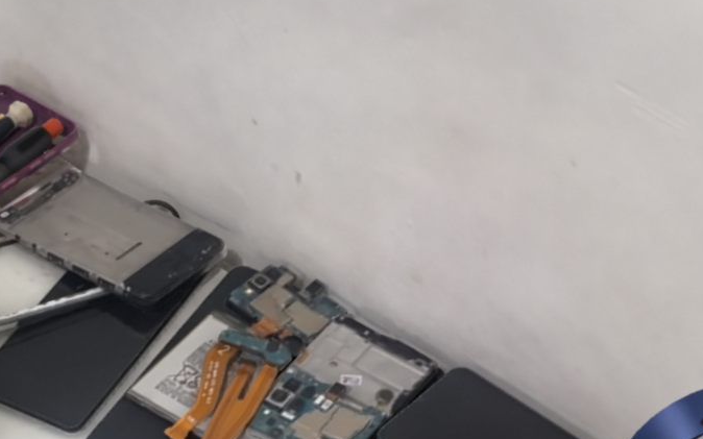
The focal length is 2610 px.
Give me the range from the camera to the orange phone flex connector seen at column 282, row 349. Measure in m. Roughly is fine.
1.5 meters from the camera.

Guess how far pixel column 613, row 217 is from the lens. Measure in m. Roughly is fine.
That's 1.3 meters.

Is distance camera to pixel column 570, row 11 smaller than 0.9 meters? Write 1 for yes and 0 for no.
0

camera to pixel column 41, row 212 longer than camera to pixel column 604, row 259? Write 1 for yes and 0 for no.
1

